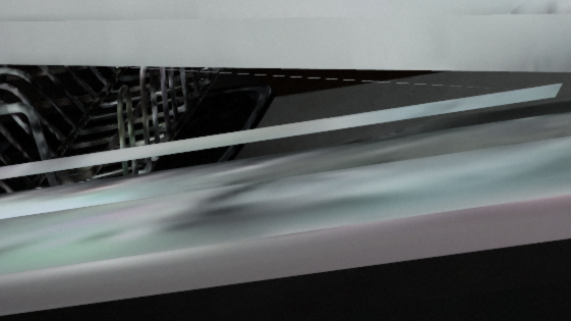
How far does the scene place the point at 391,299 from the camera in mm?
1805

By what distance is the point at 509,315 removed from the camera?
1.93 m

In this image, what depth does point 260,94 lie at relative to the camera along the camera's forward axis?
2.45 m

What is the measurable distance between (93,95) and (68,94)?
29 mm

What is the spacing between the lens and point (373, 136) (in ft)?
8.21

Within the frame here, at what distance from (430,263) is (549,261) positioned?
65 millimetres

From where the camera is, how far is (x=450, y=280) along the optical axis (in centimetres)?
181.0

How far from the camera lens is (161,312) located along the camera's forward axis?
186.0 centimetres

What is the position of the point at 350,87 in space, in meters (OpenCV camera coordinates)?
(0.045, -0.050, 2.612)

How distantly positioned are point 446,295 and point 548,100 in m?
0.71

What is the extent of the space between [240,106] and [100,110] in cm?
9.9

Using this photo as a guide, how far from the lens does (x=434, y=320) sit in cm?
193.9

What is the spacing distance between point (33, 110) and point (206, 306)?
1.124ft

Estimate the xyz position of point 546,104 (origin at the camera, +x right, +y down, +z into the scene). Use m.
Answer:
(0.170, -0.037, 2.482)

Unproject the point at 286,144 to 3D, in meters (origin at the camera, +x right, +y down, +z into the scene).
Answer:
(0.001, -0.011, 2.529)

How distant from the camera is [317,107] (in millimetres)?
2587

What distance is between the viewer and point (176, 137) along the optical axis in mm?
2440

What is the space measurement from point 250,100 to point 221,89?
26mm
